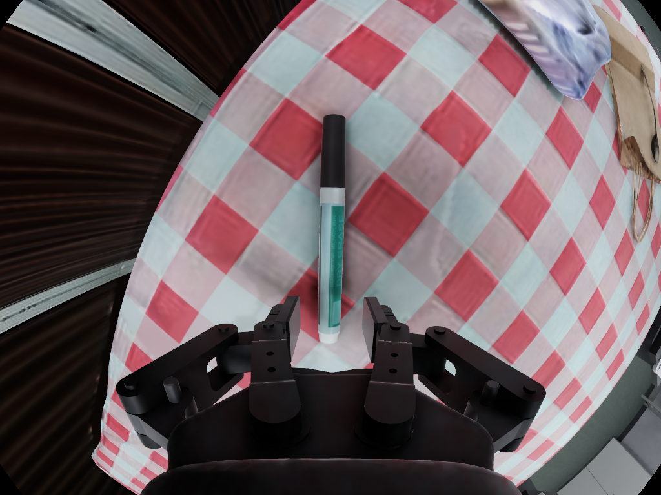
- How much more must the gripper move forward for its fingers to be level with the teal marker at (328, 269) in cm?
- 1.8 centimetres
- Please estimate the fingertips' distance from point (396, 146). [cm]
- 11.3 centimetres
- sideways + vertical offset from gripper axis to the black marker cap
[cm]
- 0.2 centimetres to the right / 8.3 centimetres up
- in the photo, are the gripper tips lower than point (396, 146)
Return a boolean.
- true
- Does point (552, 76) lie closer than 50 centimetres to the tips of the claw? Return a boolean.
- true
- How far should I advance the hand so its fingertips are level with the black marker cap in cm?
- 1.7 centimetres
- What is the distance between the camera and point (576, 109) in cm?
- 15.3 centimetres
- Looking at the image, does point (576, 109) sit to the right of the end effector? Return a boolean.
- true
